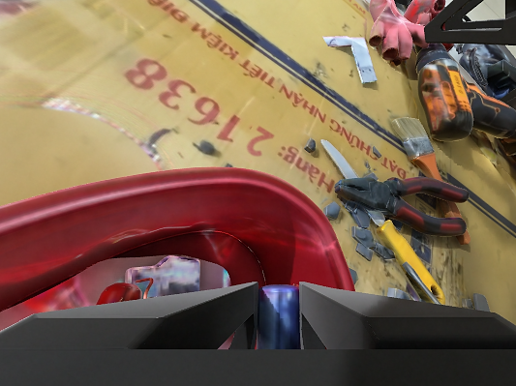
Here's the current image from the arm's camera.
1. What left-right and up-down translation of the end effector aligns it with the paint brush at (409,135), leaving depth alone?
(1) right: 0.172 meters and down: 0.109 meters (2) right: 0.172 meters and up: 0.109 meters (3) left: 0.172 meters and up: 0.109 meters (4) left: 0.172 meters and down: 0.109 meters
(2)
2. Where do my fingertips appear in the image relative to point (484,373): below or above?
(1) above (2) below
(1)
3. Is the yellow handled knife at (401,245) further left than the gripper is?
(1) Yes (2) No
(2)
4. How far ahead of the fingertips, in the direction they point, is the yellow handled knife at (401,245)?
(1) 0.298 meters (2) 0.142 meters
(2)
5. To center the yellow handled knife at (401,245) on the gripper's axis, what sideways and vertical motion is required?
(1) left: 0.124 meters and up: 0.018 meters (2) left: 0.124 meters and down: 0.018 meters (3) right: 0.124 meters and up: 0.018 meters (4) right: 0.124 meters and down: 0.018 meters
(4)
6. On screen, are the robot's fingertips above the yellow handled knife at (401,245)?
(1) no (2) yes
(1)
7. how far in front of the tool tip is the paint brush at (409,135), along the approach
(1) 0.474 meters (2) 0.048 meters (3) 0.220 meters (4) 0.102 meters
(3)
